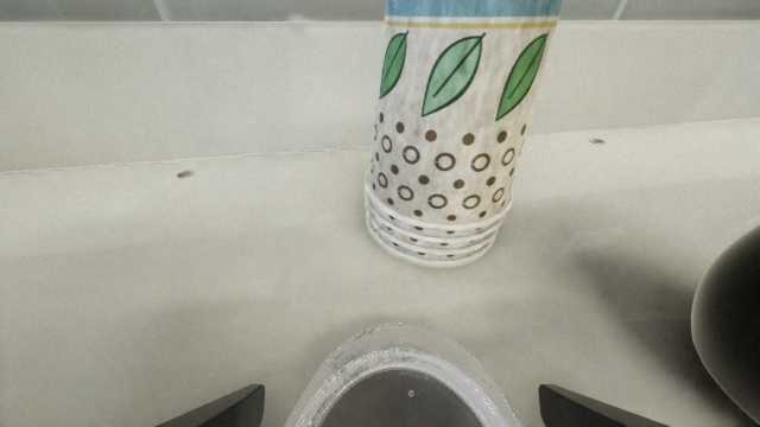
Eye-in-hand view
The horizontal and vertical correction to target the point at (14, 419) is 0.141 m to the left and 0.014 m down.
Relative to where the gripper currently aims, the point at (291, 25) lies 0.077 m to the left and 0.223 m up.
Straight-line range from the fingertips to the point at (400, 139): 0.098 m.
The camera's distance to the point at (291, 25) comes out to 0.188 m.
